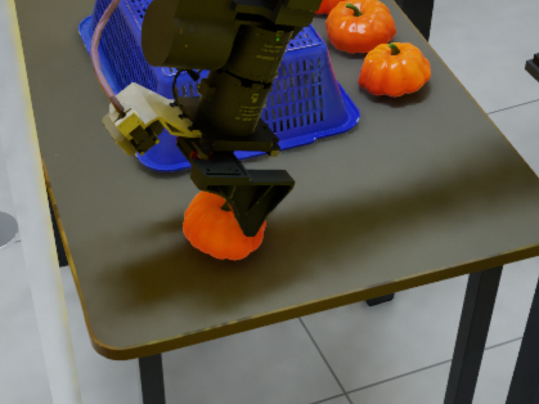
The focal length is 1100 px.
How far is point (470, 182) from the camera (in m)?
1.154
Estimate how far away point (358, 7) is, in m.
1.333
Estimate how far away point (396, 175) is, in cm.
116.8
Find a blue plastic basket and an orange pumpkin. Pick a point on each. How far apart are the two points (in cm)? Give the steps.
Blue plastic basket: at (342, 107), depth ≈ 122.8 cm
Orange pumpkin: at (372, 17), depth ≈ 130.8 cm
Difference across the image ≈ 12.9 cm
Depth difference = 130.8 - 122.8 = 8.0 cm
Distance = √(difference across the image² + depth difference²) = √(12.9² + 8.0²) = 15.2 cm
